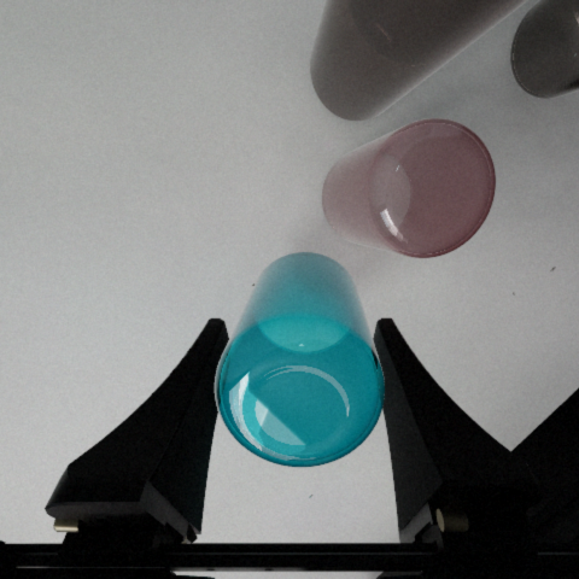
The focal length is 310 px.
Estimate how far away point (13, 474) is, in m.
0.256
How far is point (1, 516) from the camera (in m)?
0.264
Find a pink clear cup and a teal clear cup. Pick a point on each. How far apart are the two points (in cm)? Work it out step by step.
Pink clear cup: at (401, 210), depth: about 13.7 cm
Teal clear cup: at (308, 366), depth: about 10.1 cm
Gap across the image: about 7.2 cm
Depth gap = 13.7 - 10.1 = 3.6 cm
Straight-line distance = sqrt(gap across the image^2 + depth gap^2) = sqrt(7.2^2 + 3.6^2) = 8.0 cm
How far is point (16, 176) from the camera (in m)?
0.204
